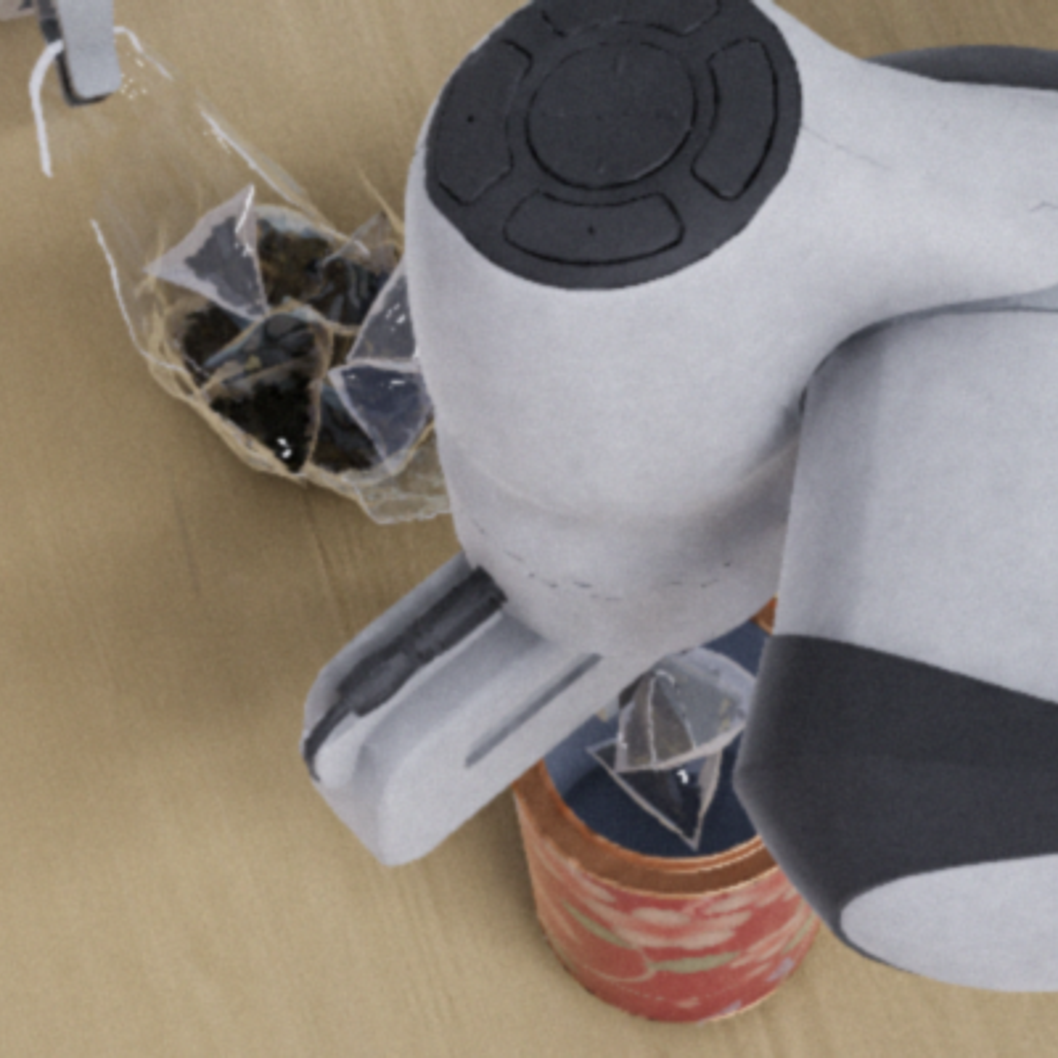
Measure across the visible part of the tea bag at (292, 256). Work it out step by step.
Actual size ~ 3.0 cm
Edges: (256, 256), (333, 256)
Apparent size = 333 - 256 = 77 px
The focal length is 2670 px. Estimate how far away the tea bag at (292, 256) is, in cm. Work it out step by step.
Depth = focal length * actual size / apparent size = 2670 * 3.0 / 77 = 104.0 cm
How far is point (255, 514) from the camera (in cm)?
102.7
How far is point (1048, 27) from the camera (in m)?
1.056
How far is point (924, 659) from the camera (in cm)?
47.8
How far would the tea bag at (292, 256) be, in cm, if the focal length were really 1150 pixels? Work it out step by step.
Depth = focal length * actual size / apparent size = 1150 * 3.0 / 77 = 44.8 cm
